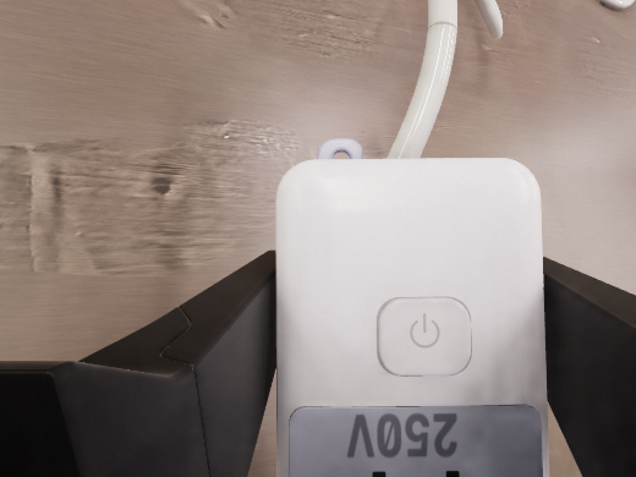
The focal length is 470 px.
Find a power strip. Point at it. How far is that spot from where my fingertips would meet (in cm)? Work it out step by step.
Where the fingertips would meet: at (388, 273), depth ≈ 11.0 cm
Power strip: at (451, 289), depth ≈ 8.5 cm
Ahead = object depth - fingertip depth = 8.5 - 11.0 = -2.5 cm
Right of the fingertips ≈ 0.9 cm
Down from the fingertips ≈ -0.1 cm
Total distance = sqrt(ahead^2 + right^2 + down^2) = sqrt((-2.5)^2 + 0.9^2 + (-0.1)^2) = 2.7 cm
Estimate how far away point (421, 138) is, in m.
0.104
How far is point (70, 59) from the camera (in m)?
0.168
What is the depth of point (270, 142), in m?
0.193
